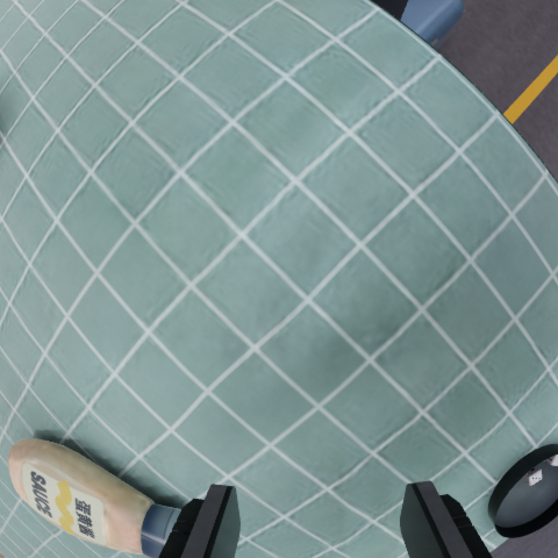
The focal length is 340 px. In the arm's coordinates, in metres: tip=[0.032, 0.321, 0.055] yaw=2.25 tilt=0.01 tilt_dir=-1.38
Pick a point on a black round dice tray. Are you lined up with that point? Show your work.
Black round dice tray: at (531, 512)
Going straight down, the gripper lands at: (316, 393)
Gap right in the image ≈ 0.176 m
Gap up in the image ≈ -0.126 m
Image right, in the arm's axes = (cos(yaw), sin(yaw)) = (cos(2.25), sin(2.25)) = (-0.628, 0.778)
Image up, in the arm's axes = (-sin(yaw), cos(yaw)) = (-0.778, -0.628)
Move = gap right × image right + gap up × image up = 0.176 × (-0.628, 0.778) + (-0.126) × (-0.778, -0.628) = (-0.012, 0.216) m
New position = tip + move = (0.032, 0.321) + (-0.012, 0.216) = (0.020, 0.537) m
Length of the move = √((-0.012)² + 0.216²) = 0.216 m
Lined up (within 0.02 m)? 0.216 ≥ 0.02, so no
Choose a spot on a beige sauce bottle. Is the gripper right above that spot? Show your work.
Beige sauce bottle: at (51, 478)
Going straight down, the gripper lands at: (316, 393)
Gap right in the image ≈ -0.171 m
Gap up in the image ≈ -0.064 m
Image right, in the arm's axes = (cos(yaw), sin(yaw)) = (cos(2.25), sin(2.25)) = (-0.628, 0.778)
Image up, in the arm's axes = (-sin(yaw), cos(yaw)) = (-0.778, -0.628)
Move = gap right × image right + gap up × image up = -0.171 × (-0.628, 0.778) + (-0.064) × (-0.778, -0.628) = (0.157, -0.093) m
New position = tip + move = (0.032, 0.321) + (0.157, -0.093) = (0.189, 0.228) m
Length of the move = √(0.157² + (-0.093)²) = 0.182 m
Lined up (within 0.02 m)? 0.182 ≥ 0.02, so no
